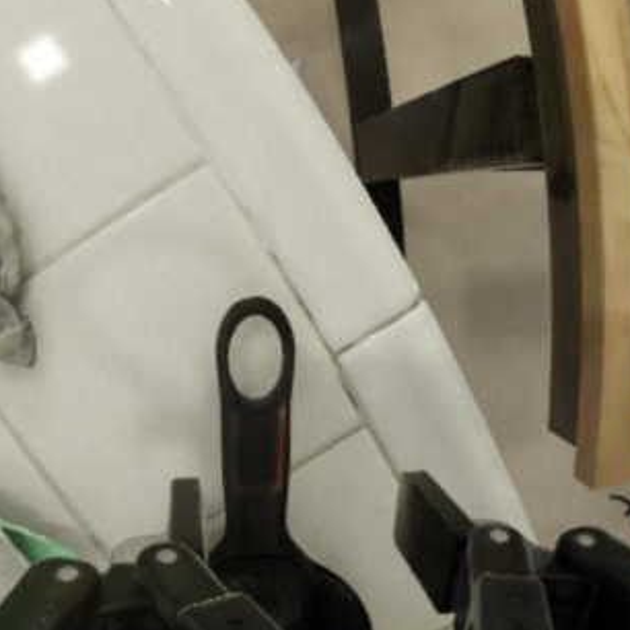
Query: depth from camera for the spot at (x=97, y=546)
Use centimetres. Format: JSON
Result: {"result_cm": 22.4}
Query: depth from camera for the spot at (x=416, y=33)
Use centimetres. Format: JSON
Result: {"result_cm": 113.6}
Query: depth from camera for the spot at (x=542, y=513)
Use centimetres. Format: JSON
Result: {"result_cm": 137.0}
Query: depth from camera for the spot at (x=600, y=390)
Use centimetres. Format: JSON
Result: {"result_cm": 46.5}
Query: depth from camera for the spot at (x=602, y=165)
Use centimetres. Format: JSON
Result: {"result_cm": 43.4}
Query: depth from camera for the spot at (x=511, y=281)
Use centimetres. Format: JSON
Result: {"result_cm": 125.5}
